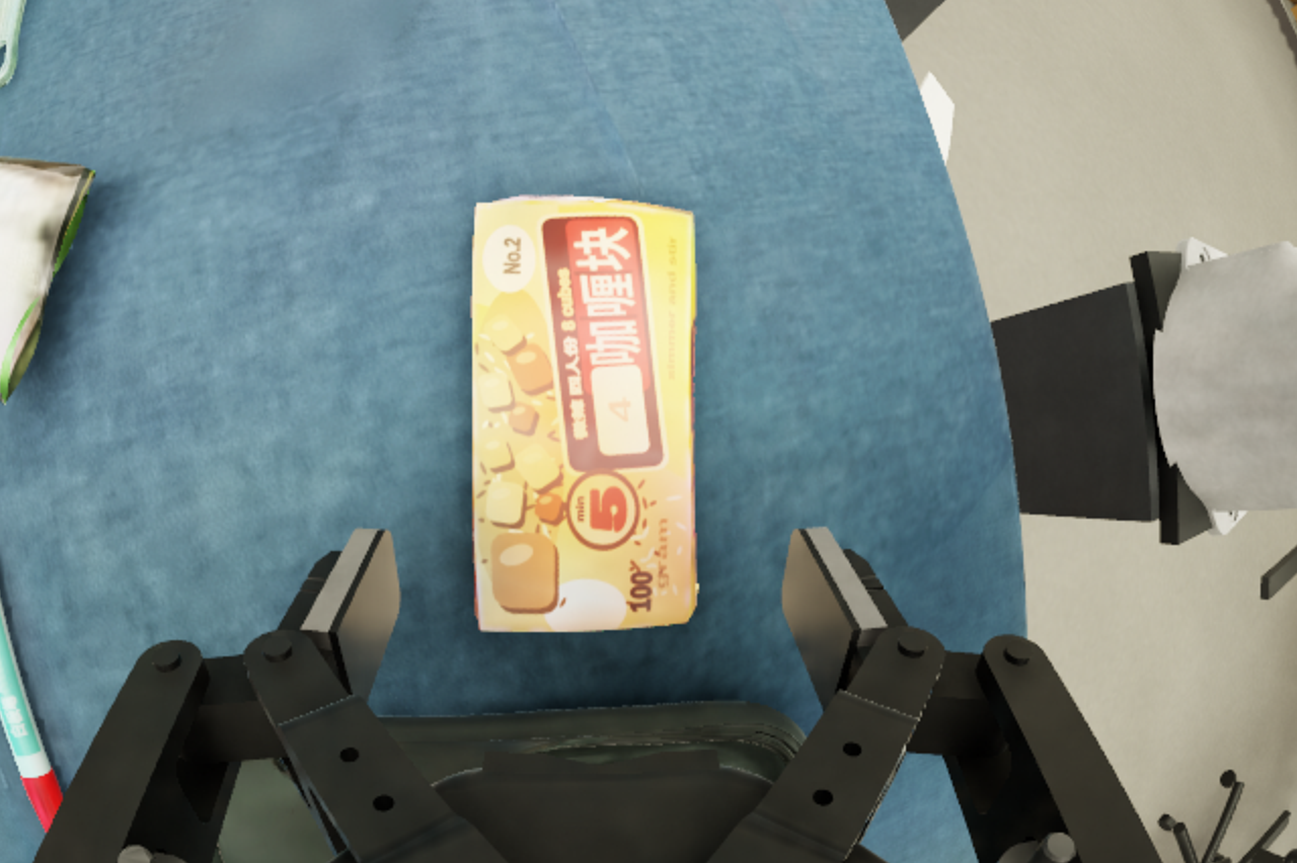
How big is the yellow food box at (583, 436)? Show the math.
Physical size ≈ 15.4 cm
Edges: (581, 196), (586, 631)
Apparent size = √((586 - 581)² + (631 - 196)²) = 435 px
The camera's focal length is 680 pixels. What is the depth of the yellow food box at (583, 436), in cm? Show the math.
Distance from the camera = focal length · physical size / apparent size = 680 · 15.4 / 435 = 24.1 cm
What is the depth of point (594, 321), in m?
0.236
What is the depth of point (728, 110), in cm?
27.2
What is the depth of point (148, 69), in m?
0.241
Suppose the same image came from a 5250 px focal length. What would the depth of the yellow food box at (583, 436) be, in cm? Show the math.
Distance from the camera = focal length · physical size / apparent size = 5250 · 15.4 / 435 = 185.9 cm
